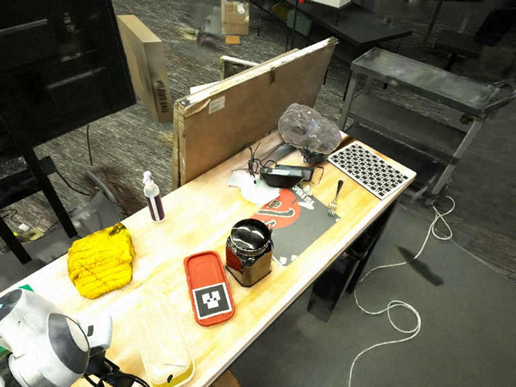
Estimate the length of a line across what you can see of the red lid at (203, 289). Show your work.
Actual span ≈ 11.6 cm
Opposite edges: (189, 293), (228, 283)
Apparent span = √((228 − 189)² + (293 − 283)²) = 40 px
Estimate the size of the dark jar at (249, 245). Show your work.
Actual span ≈ 21.2 cm
Opposite edges: (248, 287), (250, 218)
Apparent span = √((250 − 248)² + (287 − 218)²) = 69 px
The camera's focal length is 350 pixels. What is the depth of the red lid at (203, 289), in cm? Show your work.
Depth = focal length × actual span / apparent span = 350 × 11.6 / 40 = 101.5 cm
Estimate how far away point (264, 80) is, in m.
1.259
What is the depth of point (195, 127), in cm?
114.8
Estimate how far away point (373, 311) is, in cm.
204.8
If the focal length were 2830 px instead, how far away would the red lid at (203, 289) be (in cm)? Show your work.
Depth = focal length × actual span / apparent span = 2830 × 11.6 / 40 = 820.7 cm
